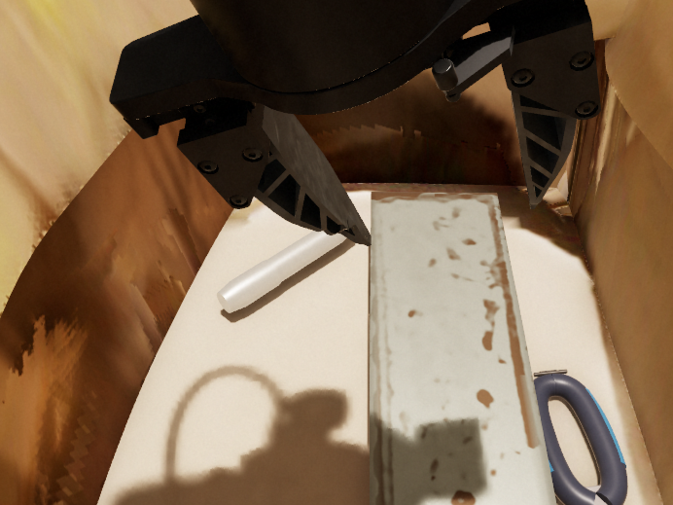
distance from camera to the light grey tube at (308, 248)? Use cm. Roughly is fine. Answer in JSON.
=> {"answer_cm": 48}
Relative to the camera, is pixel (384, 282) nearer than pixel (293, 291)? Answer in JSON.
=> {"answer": true}
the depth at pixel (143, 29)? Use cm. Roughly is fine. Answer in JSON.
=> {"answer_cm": 40}
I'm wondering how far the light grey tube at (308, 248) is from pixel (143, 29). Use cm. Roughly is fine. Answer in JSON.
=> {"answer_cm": 17}
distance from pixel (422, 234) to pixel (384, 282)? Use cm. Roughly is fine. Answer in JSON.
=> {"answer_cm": 5}
